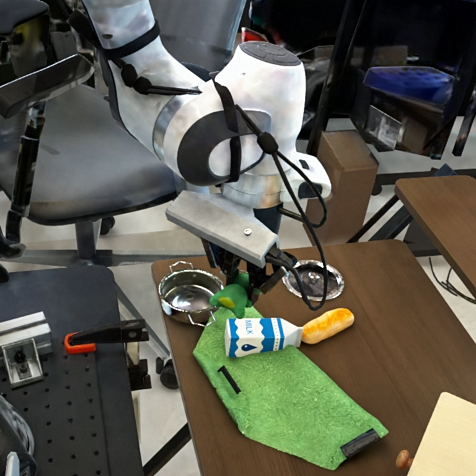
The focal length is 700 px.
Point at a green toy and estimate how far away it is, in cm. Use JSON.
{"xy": [235, 292], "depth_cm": 92.0}
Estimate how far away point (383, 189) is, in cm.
268.9
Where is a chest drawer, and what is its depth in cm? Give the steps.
Position in the image: (401, 459)
Edge pixels: (400, 469), (408, 451)
Apparent size = √((408 - 400)² + (469 - 451)²) = 20 px
Physical size ≈ 2.2 cm
Distance = focal length × physical size / apparent size = 700 × 2.2 / 20 = 77.0 cm
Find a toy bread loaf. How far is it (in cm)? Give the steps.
Position in the image: (335, 318)
Edge pixels: (320, 316), (331, 335)
Apparent size = √((331 - 320)² + (335 - 316)²) = 22 px
Physical size ≈ 3.2 cm
Distance = focal length × physical size / apparent size = 700 × 3.2 / 22 = 101.8 cm
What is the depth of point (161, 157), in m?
0.74
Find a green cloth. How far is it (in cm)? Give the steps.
Position in the image: (289, 405)
Edge pixels: (202, 331), (346, 459)
Apparent size = √((346 - 202)² + (459 - 331)²) = 193 px
Physical size ≈ 26.7 cm
Distance = focal length × physical size / apparent size = 700 × 26.7 / 193 = 96.8 cm
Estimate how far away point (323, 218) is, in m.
0.78
